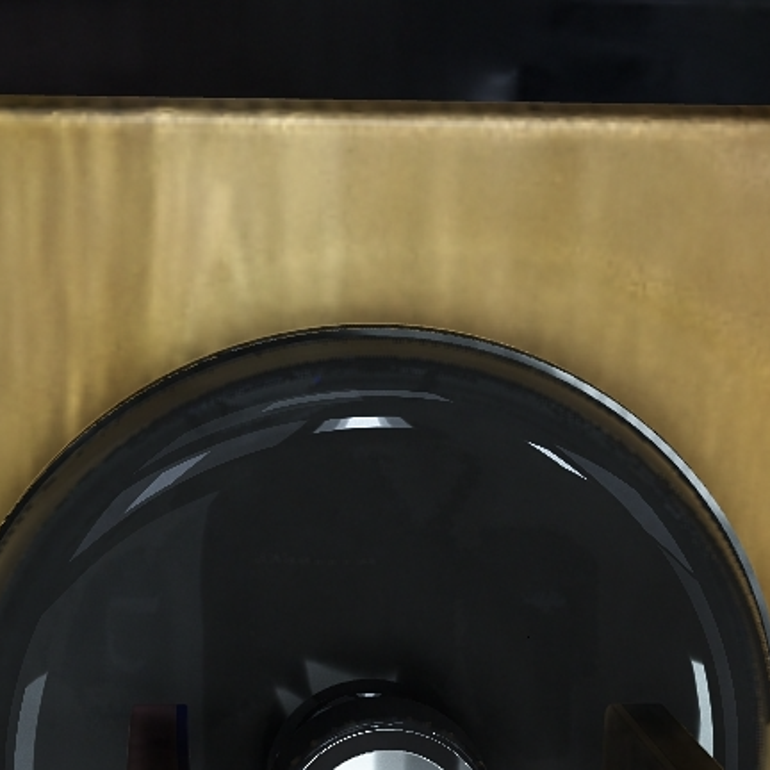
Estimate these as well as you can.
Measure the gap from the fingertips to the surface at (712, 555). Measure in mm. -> 54
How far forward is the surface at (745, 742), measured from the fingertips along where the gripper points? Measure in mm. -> 13
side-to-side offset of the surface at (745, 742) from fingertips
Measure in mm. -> 52 right
